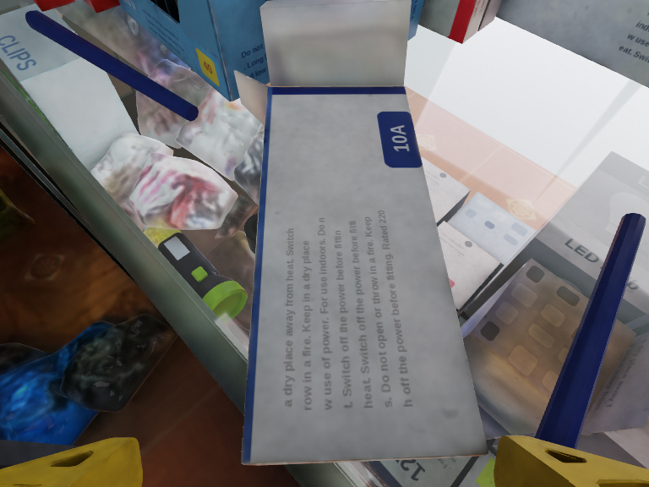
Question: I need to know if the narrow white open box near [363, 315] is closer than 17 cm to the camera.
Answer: Yep

